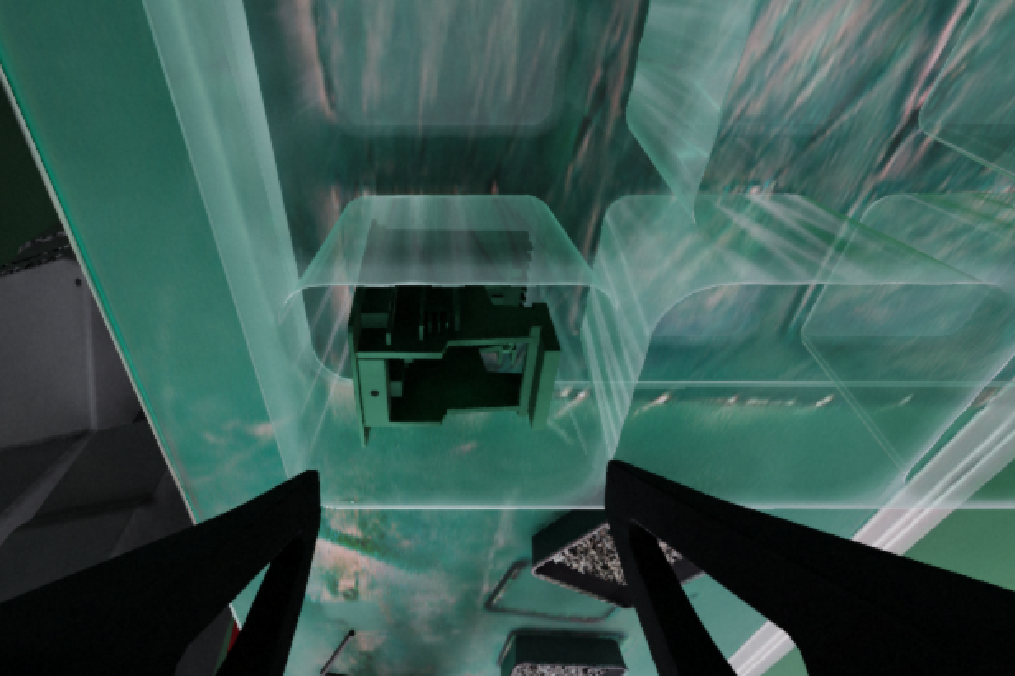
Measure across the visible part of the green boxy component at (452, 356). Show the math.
Actual size ≈ 5.7 cm
Edge pixels: (351, 367), (560, 346)
Apparent size = √((560 − 351)² + (367 − 346)²) = 210 px
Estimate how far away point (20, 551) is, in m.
0.44
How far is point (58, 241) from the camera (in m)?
0.72
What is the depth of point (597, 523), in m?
0.25
